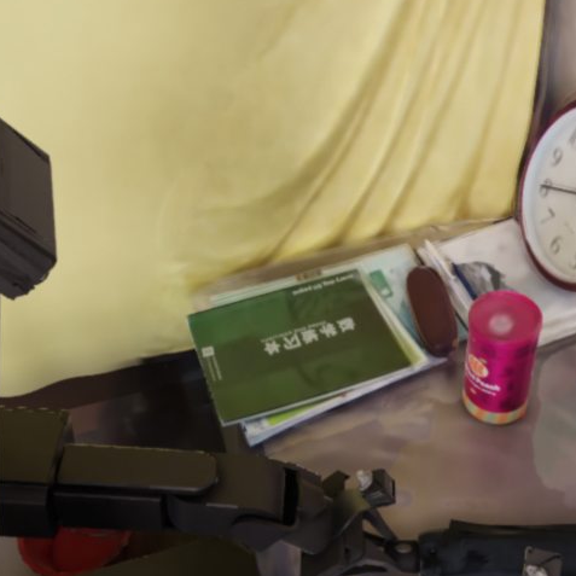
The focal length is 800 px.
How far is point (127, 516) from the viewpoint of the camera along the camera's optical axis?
767 mm

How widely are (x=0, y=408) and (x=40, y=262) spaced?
1.696 feet

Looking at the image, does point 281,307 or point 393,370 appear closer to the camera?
point 393,370

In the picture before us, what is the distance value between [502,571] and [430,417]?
0.802 feet

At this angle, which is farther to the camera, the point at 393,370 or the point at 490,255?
the point at 490,255

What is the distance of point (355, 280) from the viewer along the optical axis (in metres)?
1.152

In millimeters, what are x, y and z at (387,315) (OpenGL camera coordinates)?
(137, -38, -1111)

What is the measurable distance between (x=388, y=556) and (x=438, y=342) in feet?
1.029

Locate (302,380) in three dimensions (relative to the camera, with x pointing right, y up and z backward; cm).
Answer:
(1.8, -11.9, -103.0)

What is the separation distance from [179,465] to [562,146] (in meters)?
0.703

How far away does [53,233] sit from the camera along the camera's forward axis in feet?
1.156

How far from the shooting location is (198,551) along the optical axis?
1150 millimetres

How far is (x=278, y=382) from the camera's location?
103.2cm

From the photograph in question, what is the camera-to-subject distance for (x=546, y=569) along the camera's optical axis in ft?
2.006

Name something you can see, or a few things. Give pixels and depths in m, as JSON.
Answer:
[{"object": "large green book", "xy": [315, 353], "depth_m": 1.061}, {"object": "brown glasses case", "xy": [431, 303], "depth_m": 1.094}, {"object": "magenta snack can", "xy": [501, 367], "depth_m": 0.922}]

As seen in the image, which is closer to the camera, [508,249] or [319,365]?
[319,365]

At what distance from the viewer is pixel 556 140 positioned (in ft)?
3.703

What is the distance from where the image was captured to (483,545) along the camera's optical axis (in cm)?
81.8
